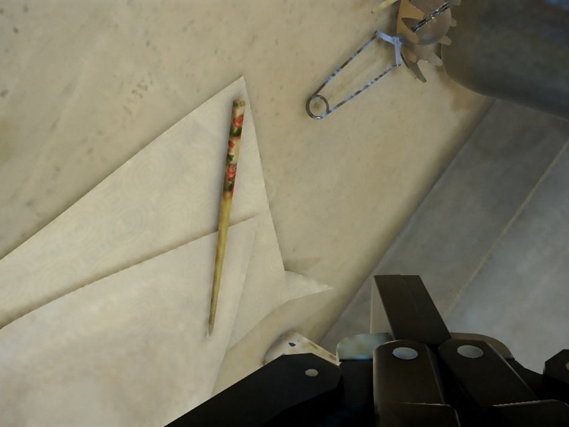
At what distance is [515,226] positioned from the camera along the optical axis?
805 millimetres

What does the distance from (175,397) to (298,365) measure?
1.508ft

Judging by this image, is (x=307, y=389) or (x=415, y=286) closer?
(x=307, y=389)

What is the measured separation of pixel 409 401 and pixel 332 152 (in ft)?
1.627

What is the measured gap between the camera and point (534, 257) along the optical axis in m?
0.784

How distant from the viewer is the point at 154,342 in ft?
1.675

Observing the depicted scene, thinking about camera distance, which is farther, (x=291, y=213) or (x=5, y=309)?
(x=291, y=213)

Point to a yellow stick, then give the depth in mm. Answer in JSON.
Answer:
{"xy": [230, 161], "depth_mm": 470}

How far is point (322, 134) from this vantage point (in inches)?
22.25

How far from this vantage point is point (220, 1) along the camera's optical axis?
397mm

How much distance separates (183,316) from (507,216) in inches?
17.31

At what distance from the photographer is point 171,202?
45.8cm

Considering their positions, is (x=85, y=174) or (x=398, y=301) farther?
(x=85, y=174)

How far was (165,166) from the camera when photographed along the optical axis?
43.4 centimetres

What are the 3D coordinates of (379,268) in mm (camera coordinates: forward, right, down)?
(823, 118, 68)

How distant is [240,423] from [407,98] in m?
0.582

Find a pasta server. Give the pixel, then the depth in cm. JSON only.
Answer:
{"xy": [410, 52], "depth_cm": 53.8}

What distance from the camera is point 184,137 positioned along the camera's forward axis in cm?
43.3

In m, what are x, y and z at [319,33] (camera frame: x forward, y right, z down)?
(0.488, 0.026, -0.132)
